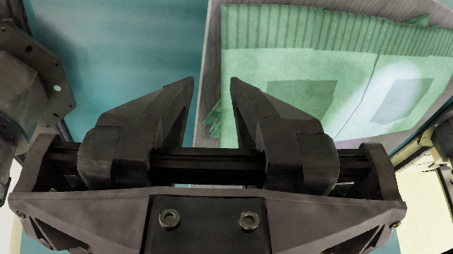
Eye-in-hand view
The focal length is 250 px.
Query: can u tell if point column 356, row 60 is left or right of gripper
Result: Right
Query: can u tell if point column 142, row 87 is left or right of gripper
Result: Left
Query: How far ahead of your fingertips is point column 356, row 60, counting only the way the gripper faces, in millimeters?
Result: 32 millimeters
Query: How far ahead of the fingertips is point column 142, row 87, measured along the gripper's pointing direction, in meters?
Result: 0.157 meters
